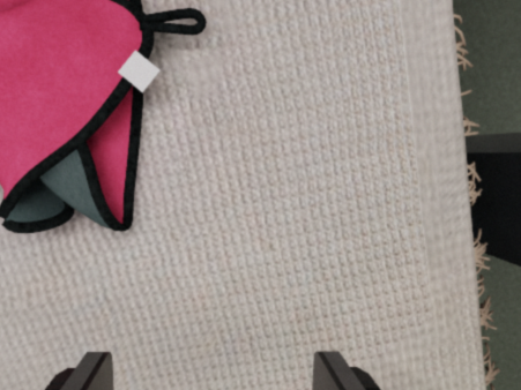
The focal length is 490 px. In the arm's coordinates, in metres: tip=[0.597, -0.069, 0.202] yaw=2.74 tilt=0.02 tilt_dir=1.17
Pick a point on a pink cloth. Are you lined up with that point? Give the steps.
Pink cloth: at (36, 109)
Spot straight below the gripper: (214, 241)
Error right in the image: about -0.120 m
Error up in the image: about 0.097 m
Image right, in the arm's axes = (cos(yaw), sin(yaw)) = (cos(2.74), sin(2.74)) = (-0.920, 0.391)
Image up, in the arm's axes = (-sin(yaw), cos(yaw)) = (-0.391, -0.920)
Move = error right * image right + error up * image up = -0.120 * (-0.920, 0.391) + 0.097 * (-0.391, -0.920) = (0.072, -0.136) m
Target = tip + move = (0.597, -0.069) + (0.072, -0.136) = (0.669, -0.205) m
Distance to move = sqrt(0.072^2 + (-0.136)^2) = 0.154 m
Lined up (within 0.02 m)? 0.154 >= 0.02, so no
